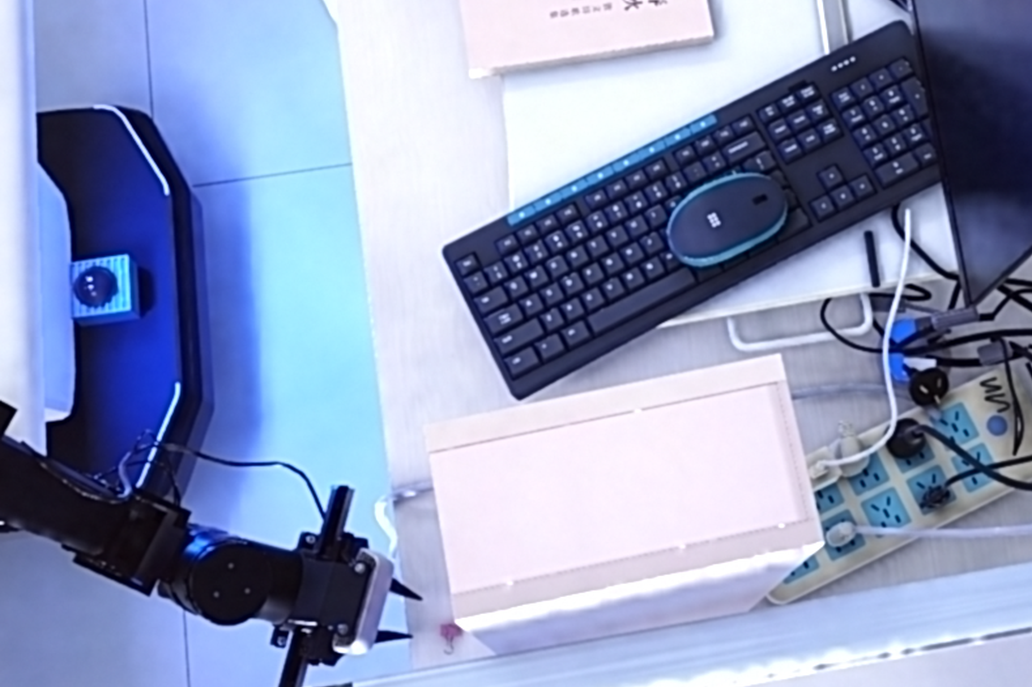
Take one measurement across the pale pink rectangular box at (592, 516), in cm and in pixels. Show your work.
Real span ≈ 20.9 cm
Opposite edges: (444, 546), (808, 473)
Span in pixels = √((808 - 444)² + (546 - 473)²) = 371 px
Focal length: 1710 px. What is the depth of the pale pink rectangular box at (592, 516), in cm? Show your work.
Depth = focal length × real span / span in pixels = 1710 × 20.9 / 371 = 96.3 cm
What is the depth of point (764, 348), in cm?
146.6
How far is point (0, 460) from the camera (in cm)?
109.0
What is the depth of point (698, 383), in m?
0.991
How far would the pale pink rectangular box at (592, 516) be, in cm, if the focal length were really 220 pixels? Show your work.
Depth = focal length × real span / span in pixels = 220 × 20.9 / 371 = 12.4 cm
